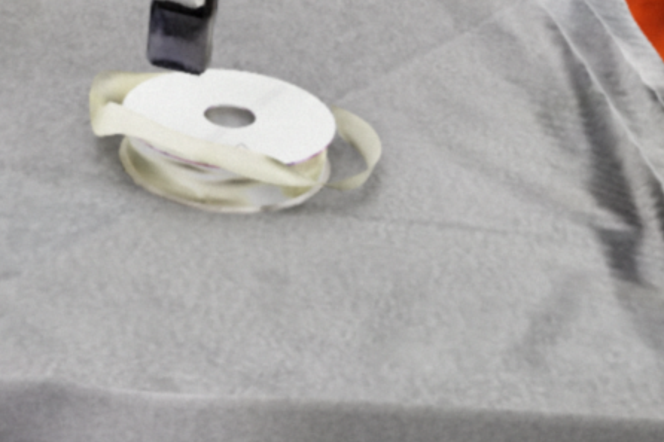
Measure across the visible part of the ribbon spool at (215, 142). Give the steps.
Physical span ≈ 10.1 cm
Edges: (122, 142), (379, 142)
Span in pixels = 379 - 122 = 257 px
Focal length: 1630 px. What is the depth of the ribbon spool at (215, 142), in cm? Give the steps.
Depth = focal length · physical span / span in pixels = 1630 · 10.1 / 257 = 64.1 cm
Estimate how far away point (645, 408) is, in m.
0.53
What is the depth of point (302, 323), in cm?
54.9
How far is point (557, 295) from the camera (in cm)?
58.8
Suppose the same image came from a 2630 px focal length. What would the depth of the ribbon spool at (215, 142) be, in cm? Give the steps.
Depth = focal length · physical span / span in pixels = 2630 · 10.1 / 257 = 103.4 cm
